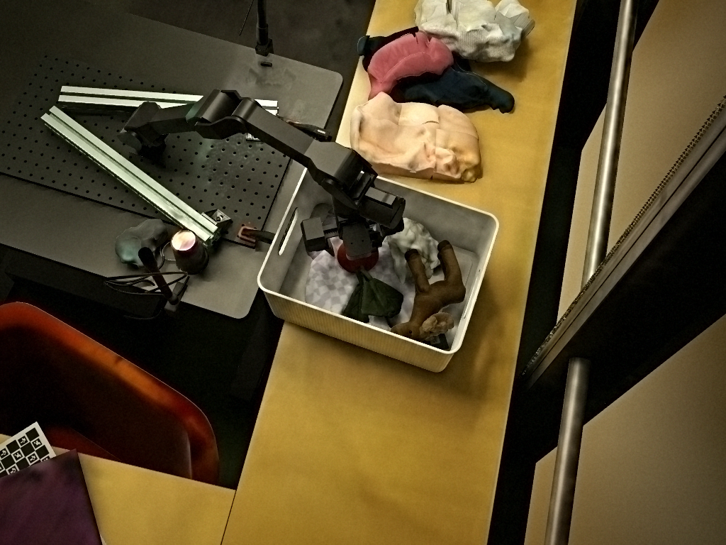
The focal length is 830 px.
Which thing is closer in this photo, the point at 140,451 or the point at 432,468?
the point at 432,468

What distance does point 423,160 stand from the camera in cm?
171.8

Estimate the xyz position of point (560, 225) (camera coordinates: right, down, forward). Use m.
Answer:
(0.602, -0.144, 2.513)

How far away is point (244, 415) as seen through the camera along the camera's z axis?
90.52 inches

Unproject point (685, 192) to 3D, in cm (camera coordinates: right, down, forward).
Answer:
(35.0, -8.7, 89.7)

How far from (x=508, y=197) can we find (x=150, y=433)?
2.923ft

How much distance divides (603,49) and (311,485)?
54.64 inches

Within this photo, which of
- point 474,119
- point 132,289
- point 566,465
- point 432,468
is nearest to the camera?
point 566,465

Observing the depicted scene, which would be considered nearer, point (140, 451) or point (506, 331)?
point (506, 331)

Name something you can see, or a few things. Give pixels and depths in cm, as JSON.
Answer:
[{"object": "brown plush moose", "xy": [430, 325], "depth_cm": 153.1}, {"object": "peach cloth", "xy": [374, 127], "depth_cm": 172.7}]

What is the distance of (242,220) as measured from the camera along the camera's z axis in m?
1.670

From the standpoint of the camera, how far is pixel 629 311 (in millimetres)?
1192

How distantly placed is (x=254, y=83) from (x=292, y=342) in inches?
23.57

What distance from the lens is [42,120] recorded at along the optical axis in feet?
5.757

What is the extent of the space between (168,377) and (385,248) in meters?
0.983

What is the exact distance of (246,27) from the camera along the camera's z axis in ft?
9.212

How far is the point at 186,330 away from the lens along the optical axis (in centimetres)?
239.0

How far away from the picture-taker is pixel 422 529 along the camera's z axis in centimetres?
147.2
